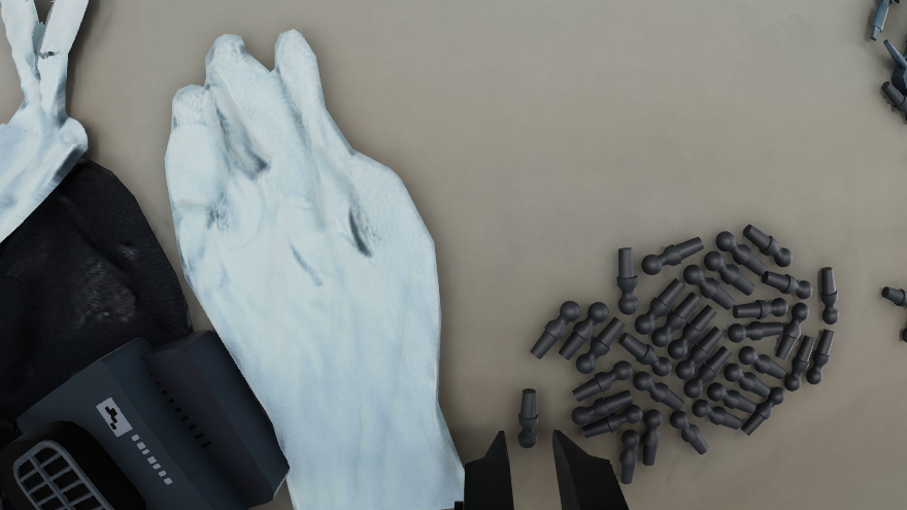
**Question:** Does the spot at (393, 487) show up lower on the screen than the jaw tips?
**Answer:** yes

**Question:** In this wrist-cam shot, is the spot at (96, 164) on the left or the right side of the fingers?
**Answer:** left

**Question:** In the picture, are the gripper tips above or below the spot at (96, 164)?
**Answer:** below

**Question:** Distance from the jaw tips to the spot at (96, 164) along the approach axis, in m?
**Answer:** 0.008 m

